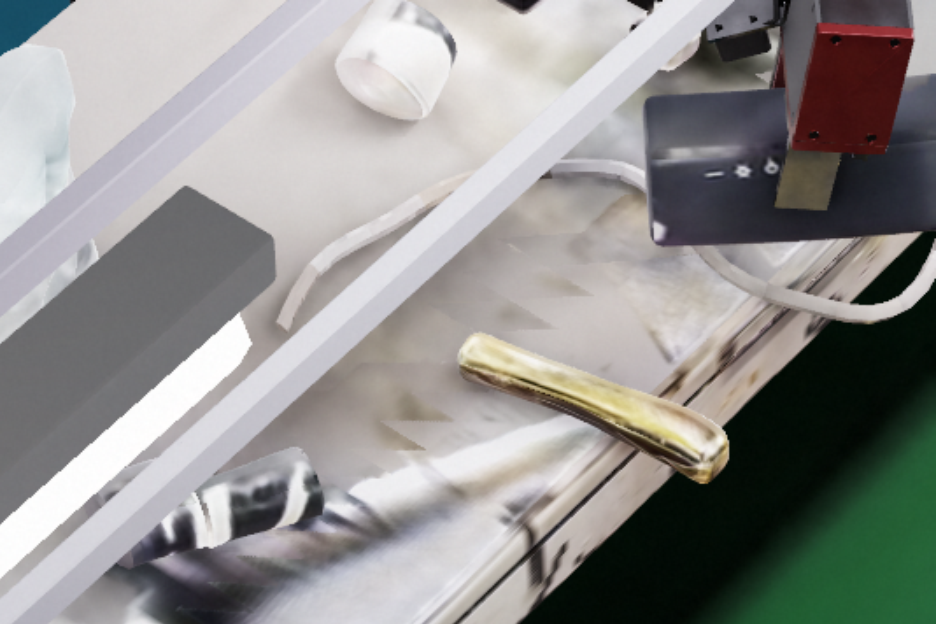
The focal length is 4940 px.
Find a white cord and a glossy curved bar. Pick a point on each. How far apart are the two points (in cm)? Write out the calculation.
White cord: at (819, 307), depth ≈ 235.2 cm
Glossy curved bar: at (567, 390), depth ≈ 229.0 cm
Offset in the image plane ≈ 13.0 cm
Depth offset = 235.2 - 229.0 = 6.2 cm
Total distance = sqrt(offset in the image plane^2 + depth offset^2) = sqrt(13.0^2 + 6.2^2) = 14.4 cm
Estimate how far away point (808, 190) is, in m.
2.274
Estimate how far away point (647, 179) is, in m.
2.294
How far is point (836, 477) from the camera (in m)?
2.895
